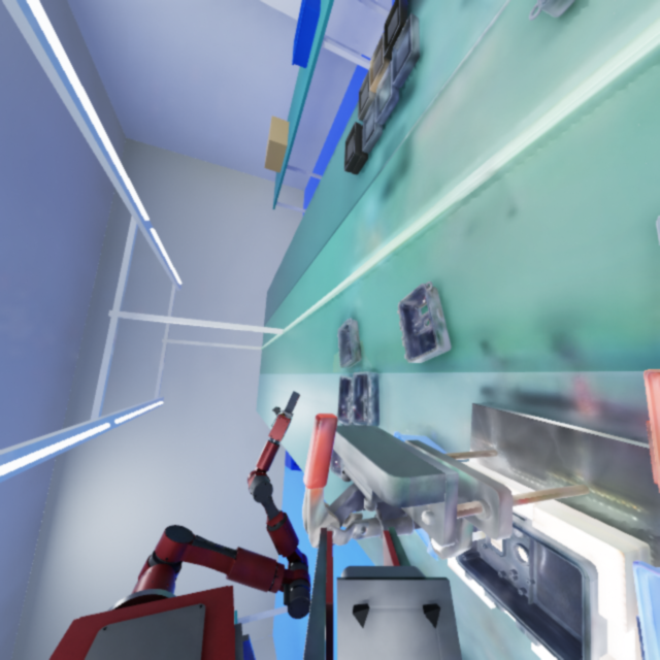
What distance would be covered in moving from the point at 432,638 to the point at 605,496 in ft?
1.047

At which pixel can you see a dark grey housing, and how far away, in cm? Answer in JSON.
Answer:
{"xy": [425, 345], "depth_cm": 53.1}

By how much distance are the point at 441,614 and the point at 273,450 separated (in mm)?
900

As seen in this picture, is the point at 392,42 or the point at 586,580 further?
the point at 392,42

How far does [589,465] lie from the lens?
0.865ft

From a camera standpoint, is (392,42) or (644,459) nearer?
(644,459)

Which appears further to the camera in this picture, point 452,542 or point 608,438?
point 608,438

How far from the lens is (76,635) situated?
0.445 metres

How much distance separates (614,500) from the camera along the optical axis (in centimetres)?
24.5

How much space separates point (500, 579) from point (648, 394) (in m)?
0.268

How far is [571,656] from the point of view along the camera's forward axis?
0.755 ft

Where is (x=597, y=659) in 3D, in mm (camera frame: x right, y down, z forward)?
(218, 269, 215)

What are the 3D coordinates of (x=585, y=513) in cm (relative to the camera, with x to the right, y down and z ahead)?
(25.4, 18.2, 26.3)

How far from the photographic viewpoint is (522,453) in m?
0.323

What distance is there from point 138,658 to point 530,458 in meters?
0.653

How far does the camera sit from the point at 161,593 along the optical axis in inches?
21.53

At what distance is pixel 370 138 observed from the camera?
828 millimetres

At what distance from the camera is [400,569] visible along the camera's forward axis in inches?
2.93
